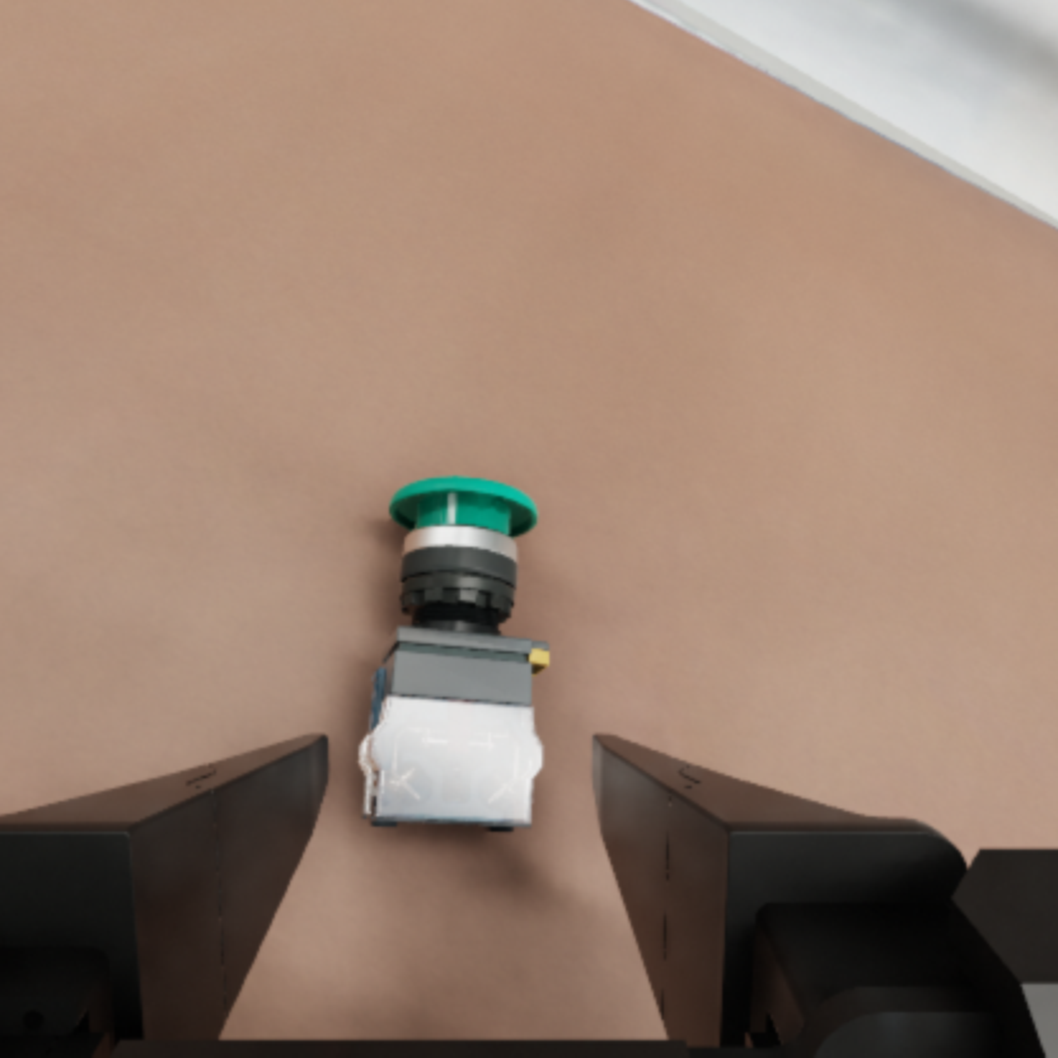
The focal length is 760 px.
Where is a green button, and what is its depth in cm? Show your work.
Position in the image: (466, 708)
Opposite edges: (446, 823), (468, 478)
Span in pixels = √((468 - 446)² + (823 - 478)²) = 346 px
Real span ≈ 7.5 cm
Depth = focal length × real span / span in pixels = 760 × 7.5 / 346 = 16.5 cm
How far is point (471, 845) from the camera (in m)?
0.18
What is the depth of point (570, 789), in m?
0.19
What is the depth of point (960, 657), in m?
0.24
